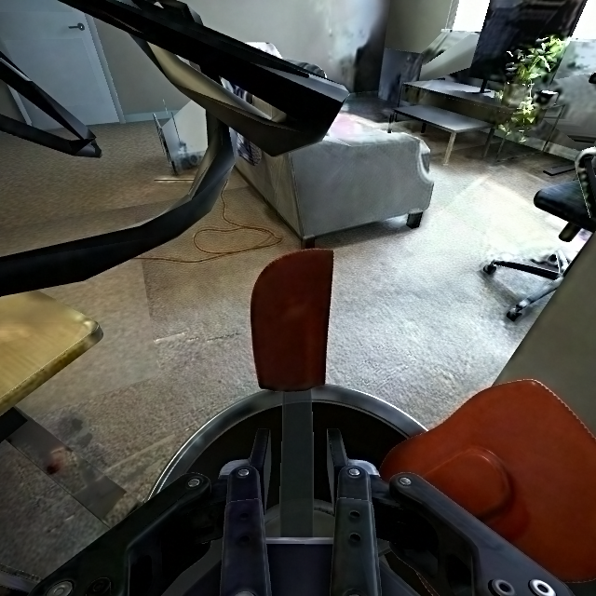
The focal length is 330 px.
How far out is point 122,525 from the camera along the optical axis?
0.335ft

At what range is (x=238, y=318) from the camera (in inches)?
59.44

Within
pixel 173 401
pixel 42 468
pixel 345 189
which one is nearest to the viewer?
pixel 42 468

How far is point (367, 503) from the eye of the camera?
105mm

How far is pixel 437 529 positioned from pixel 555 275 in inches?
71.66

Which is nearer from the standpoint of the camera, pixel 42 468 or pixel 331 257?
pixel 331 257

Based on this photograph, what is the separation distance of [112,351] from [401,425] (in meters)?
1.46

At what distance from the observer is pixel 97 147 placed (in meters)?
0.07

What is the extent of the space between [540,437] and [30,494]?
1322 mm

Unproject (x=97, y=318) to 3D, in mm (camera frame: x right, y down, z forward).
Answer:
(-924, 92, 1511)

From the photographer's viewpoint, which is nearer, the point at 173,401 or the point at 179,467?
the point at 179,467

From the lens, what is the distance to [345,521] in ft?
0.32

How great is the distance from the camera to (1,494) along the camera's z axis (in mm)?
961

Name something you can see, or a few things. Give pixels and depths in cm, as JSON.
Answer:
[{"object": "utensil", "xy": [298, 331], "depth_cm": 15.2}, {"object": "office chair", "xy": [574, 202], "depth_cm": 119.2}]

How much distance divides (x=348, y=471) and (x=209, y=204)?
12.0 cm

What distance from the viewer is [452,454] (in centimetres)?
14.0

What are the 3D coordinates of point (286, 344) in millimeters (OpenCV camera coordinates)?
(-5, 22, 154)

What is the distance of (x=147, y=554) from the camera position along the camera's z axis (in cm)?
10.1
